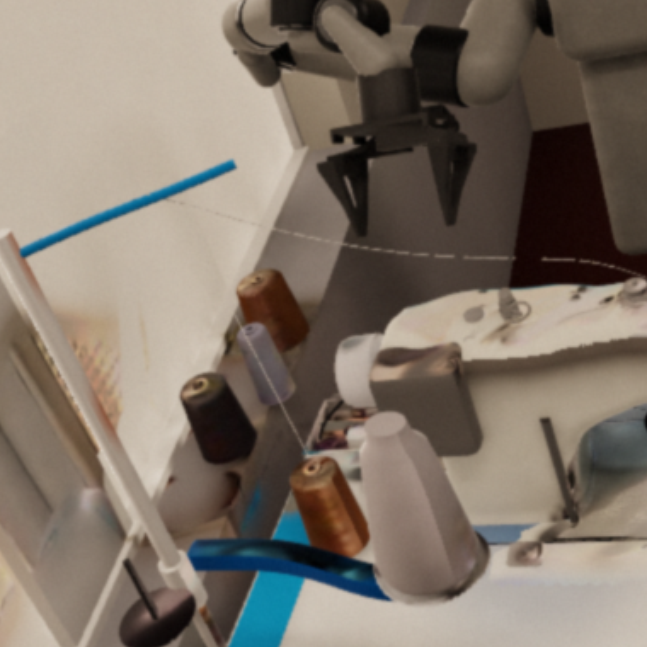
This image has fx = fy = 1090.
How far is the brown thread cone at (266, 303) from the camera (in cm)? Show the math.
True size ≈ 12.1 cm
Edges: (251, 272), (289, 348)
Size in pixels = √((289 − 251)² + (348 − 272)²) = 85 px
Distance from the camera = focal length × true size ÷ size in pixels = 1090 × 12.1 ÷ 85 = 155.2 cm
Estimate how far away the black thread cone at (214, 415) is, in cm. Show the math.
True size ≈ 11.7 cm
Edges: (195, 376), (237, 459)
Size in pixels = √((237 − 195)² + (459 − 376)²) = 93 px
Distance from the camera = focal length × true size ÷ size in pixels = 1090 × 11.7 ÷ 93 = 137.1 cm
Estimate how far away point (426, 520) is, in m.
0.802
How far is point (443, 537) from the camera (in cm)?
81.1
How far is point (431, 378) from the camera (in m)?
1.048
